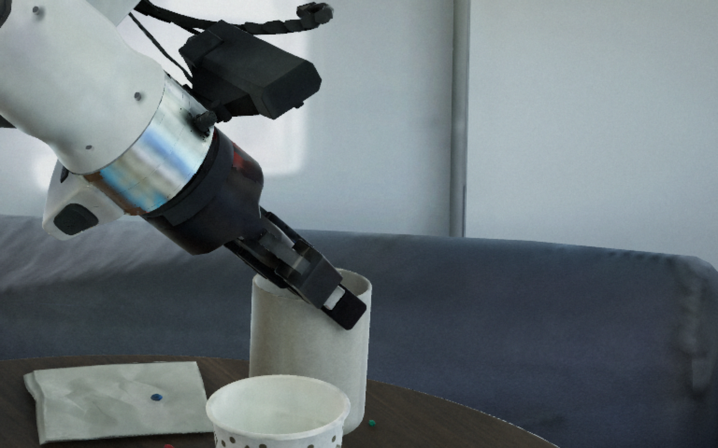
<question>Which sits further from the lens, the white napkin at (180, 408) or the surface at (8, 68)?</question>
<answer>the white napkin at (180, 408)</answer>
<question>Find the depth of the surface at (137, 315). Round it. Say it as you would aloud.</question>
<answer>three hundred three centimetres</answer>
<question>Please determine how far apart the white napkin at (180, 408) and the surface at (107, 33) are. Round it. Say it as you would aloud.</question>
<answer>thirty-nine centimetres</answer>
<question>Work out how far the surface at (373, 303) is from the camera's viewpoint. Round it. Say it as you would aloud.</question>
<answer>three hundred one centimetres</answer>
